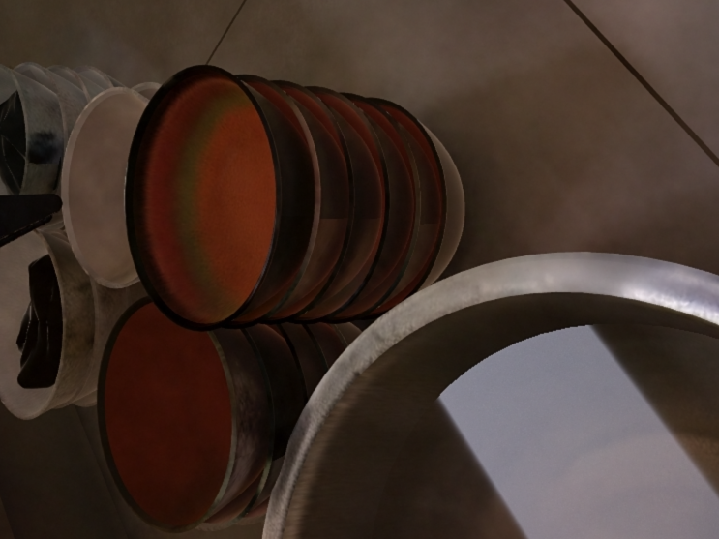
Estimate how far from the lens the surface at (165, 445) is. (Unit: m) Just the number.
0.517
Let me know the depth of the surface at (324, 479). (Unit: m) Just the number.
0.464
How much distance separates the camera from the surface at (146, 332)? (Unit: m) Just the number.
0.507
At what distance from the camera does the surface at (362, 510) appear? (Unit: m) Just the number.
0.484
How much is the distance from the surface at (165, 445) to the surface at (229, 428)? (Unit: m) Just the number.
0.045
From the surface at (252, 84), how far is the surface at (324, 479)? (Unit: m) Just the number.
0.201
